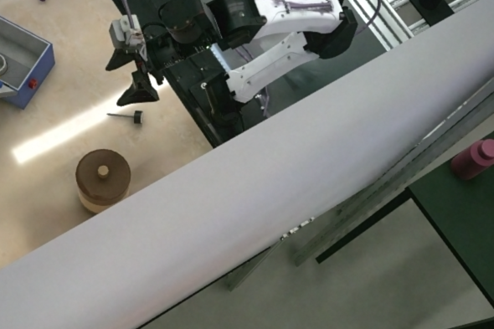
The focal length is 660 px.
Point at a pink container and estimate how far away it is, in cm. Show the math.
Location: (475, 163)
Edges: (467, 147), (482, 170)
Apparent span = sqrt((482 - 467)^2 + (170 - 147)^2) = 27 px
Physical span: about 6.4 cm
Distance from the camera = focal length * physical span / apparent span = 660 * 6.4 / 27 = 156.4 cm
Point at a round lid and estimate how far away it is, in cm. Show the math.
Location: (107, 181)
Edges: (75, 174), (130, 174)
Apparent span = 130 - 75 = 55 px
Physical span: about 11.3 cm
Distance from the camera = focal length * physical span / apparent span = 660 * 11.3 / 55 = 135.6 cm
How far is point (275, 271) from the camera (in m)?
2.25
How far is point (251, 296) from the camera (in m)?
2.22
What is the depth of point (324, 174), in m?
1.00
